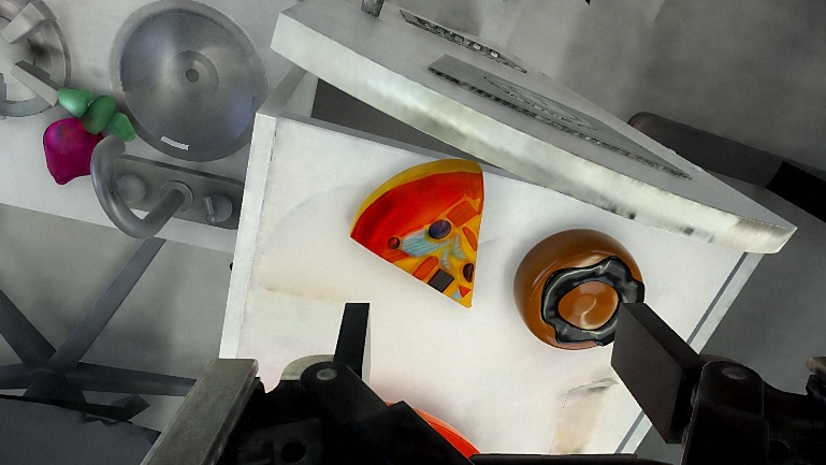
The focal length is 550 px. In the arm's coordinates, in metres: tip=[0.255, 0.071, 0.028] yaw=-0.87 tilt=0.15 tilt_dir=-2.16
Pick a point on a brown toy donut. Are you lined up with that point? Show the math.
Brown toy donut: pixel (576, 273)
Where the gripper would land: (455, 214)
Error right in the picture ~ 0.054 m
Error up in the picture ~ -0.026 m
Picture right, in the arm's axes = (cos(yaw), sin(yaw)) = (cos(-0.87), sin(-0.87)) = (0.645, -0.764)
Picture up, in the arm's axes = (-sin(yaw), cos(yaw)) = (0.764, 0.645)
Move = error right * picture right + error up * picture up = 0.054 * (0.645, -0.764) + (-0.026) * (0.764, 0.645) = (0.015, -0.058) m
New position = tip + move = (0.255, 0.071) + (0.015, -0.058) = (0.270, 0.013) m
Distance to move = sqrt(0.015**2 + (-0.058)**2) = 0.060 m
Lined up (within 0.02 m)? 0.060 >= 0.02, so no
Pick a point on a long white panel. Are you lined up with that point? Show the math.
Long white panel: pixel (442, 83)
Where the gripper would land: (455, 214)
Error right in the picture ~ -0.008 m
Error up in the picture ~ 0.054 m
Picture right, in the arm's axes = (cos(yaw), sin(yaw)) = (cos(-0.87), sin(-0.87)) = (0.645, -0.764)
Picture up, in the arm's axes = (-sin(yaw), cos(yaw)) = (0.764, 0.645)
Move = error right * picture right + error up * picture up = -0.008 * (0.645, -0.764) + 0.054 * (0.764, 0.645) = (0.036, 0.041) m
New position = tip + move = (0.255, 0.071) + (0.036, 0.041) = (0.291, 0.112) m
Distance to move = sqrt(0.036**2 + 0.041**2) = 0.055 m
Lined up (within 0.02 m)? 0.055 >= 0.02, so no
